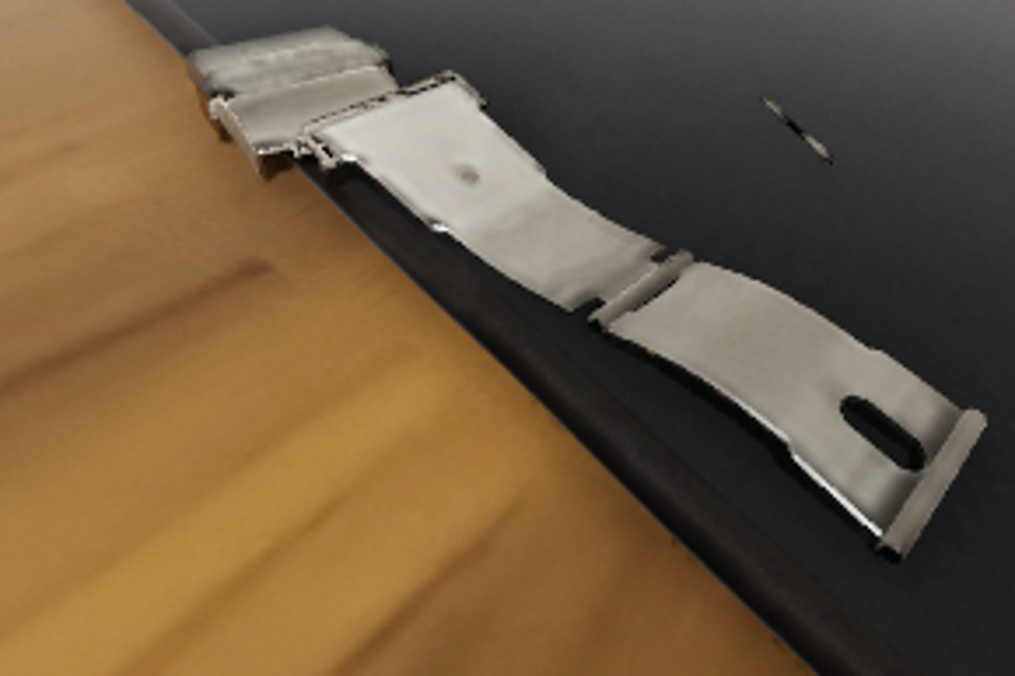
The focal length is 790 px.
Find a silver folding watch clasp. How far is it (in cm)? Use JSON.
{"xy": [719, 348], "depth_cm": 7.5}
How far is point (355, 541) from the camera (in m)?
0.065
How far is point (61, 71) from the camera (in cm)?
11.8
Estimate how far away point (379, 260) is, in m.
0.092
